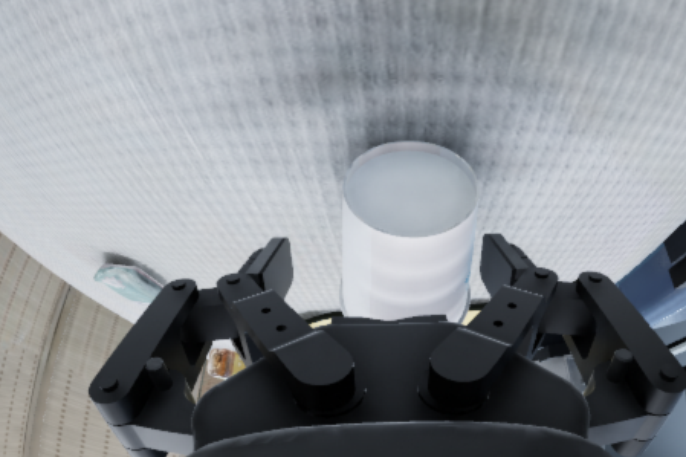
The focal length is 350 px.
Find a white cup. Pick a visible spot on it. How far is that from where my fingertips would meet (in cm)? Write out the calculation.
Where the fingertips would meet: pixel (386, 251), depth ~ 15.5 cm
White cup: pixel (420, 272), depth ~ 12.2 cm
Forward = object depth - fingertip depth = 12.2 - 15.5 = -3.3 cm
Right of the fingertips ~ 1.1 cm
Down from the fingertips ~ 0.3 cm
Distance = sqrt(forward**2 + right**2 + down**2) = sqrt((-3.3)**2 + 1.1**2 + 0.3**2) = 3.5 cm
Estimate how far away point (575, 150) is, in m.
0.146
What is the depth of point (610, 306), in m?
0.080
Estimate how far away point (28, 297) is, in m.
0.485
